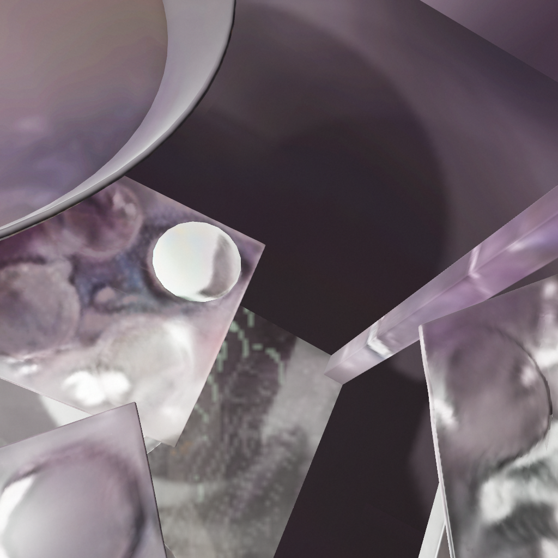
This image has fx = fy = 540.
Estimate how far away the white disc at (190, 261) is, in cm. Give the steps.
Physical size ≈ 10.6 cm
Edge pixels: (152, 261), (240, 261)
Size in the image = 240 − 152 = 88 px
Distance from the camera = focal length × physical size / size in the image = 540 × 10.6 / 88 = 65.0 cm
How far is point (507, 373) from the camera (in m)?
0.393
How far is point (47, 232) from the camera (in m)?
0.618
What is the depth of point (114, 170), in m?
0.450
